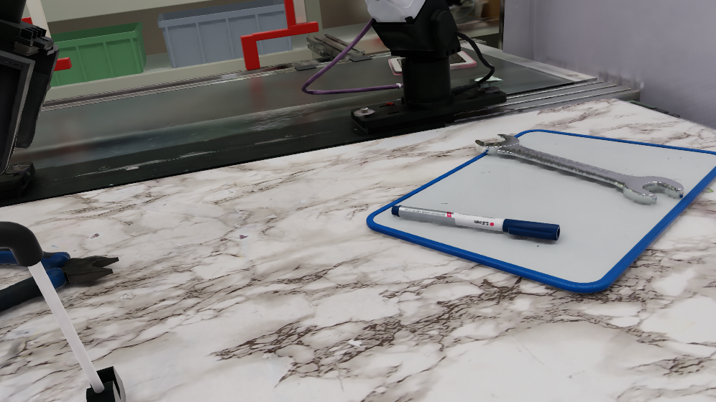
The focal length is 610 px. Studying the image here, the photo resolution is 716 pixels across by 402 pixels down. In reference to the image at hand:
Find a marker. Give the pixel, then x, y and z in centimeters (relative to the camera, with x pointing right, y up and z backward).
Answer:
[458,217], at (8.2, -1.4, -50.5)

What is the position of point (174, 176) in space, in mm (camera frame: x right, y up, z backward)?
(-217, 28, -714)

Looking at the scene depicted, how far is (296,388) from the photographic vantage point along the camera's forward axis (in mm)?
347

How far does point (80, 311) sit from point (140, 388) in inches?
4.75

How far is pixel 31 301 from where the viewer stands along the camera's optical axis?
1.539 ft

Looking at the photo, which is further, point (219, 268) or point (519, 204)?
point (519, 204)

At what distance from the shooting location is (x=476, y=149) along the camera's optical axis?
2.199 ft

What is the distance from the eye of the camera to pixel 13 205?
678 millimetres

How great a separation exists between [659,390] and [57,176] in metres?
0.703

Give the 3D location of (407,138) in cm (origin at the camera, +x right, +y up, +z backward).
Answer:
(6.1, 7.7, -75.7)

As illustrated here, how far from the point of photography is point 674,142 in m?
0.652

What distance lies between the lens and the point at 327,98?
994 millimetres

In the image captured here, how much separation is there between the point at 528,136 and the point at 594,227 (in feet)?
0.793

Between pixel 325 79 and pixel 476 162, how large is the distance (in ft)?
1.846

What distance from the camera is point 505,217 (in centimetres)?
51.5

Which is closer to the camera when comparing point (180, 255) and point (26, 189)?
point (180, 255)

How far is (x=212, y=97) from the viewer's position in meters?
1.094

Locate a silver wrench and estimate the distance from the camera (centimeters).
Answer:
(630, 183), 53.2 centimeters

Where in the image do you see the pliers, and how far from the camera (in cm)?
(7, 298), 45.4 cm

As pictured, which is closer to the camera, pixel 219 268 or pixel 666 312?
pixel 666 312
